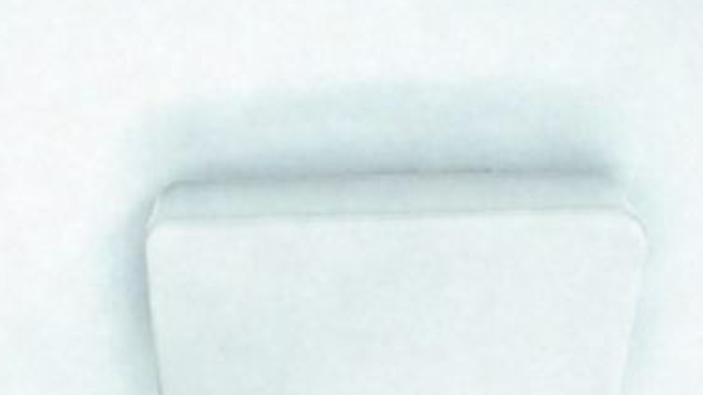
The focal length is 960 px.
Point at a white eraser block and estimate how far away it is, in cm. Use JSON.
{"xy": [429, 321], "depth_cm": 11.0}
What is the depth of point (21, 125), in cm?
10.8
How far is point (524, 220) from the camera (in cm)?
10.4
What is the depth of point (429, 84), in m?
0.11
